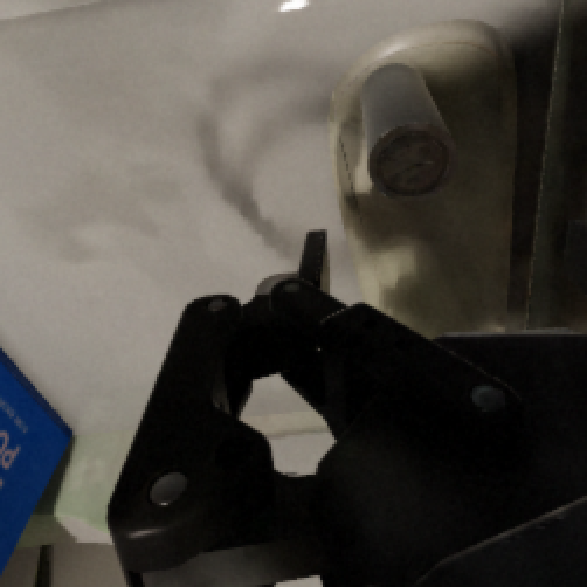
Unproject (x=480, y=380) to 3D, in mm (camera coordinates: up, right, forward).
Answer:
(-13, 32, 76)

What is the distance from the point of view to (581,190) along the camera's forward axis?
299mm

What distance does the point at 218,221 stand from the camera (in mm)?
338

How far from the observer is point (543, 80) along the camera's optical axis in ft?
0.775

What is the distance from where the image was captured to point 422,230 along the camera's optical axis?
32.1cm

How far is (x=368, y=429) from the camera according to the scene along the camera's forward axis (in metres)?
0.080

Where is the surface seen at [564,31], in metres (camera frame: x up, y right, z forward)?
(0.163, 0.171, 0.223)

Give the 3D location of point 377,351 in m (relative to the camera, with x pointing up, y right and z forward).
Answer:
(-0.009, 0.017, 0.085)

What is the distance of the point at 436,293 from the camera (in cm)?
37.0

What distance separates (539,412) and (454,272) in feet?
0.957

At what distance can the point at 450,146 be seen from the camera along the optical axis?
0.584 ft

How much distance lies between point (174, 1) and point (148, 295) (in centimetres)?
24.5

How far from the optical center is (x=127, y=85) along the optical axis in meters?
0.265

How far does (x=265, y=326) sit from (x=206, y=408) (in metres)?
0.032

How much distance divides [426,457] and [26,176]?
1.132 feet

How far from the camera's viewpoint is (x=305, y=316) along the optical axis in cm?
10.4
